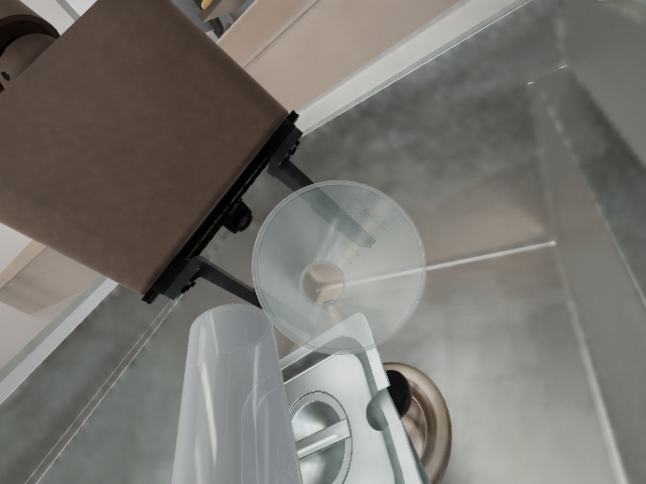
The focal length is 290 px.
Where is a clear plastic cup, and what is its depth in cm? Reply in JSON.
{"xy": [319, 277], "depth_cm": 31.1}
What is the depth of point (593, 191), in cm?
10.6
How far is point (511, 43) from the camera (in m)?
0.177
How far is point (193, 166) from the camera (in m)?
0.160
